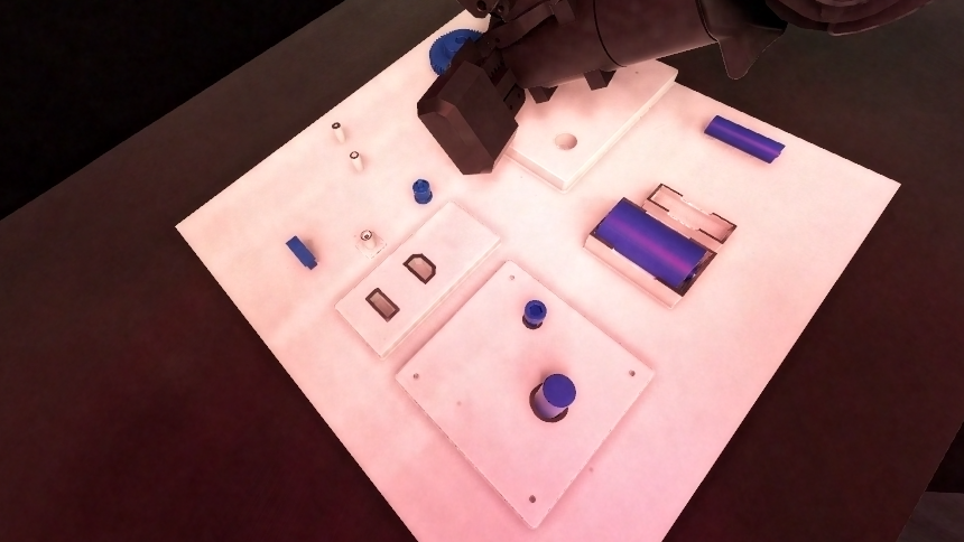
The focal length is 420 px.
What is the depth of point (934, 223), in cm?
27.9
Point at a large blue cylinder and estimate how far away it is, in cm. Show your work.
Pixel: (628, 226)
Edge pixels: (637, 265), (663, 222)
Apparent span = √((663 - 637)² + (265 - 222)²) = 50 px
True span ≈ 3.1 cm
Depth = focal length · true span / apparent span = 420 · 3.1 / 50 = 26.0 cm
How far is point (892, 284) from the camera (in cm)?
26.4
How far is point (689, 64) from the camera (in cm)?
37.4
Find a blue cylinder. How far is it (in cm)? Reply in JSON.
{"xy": [719, 125], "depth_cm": 31.4}
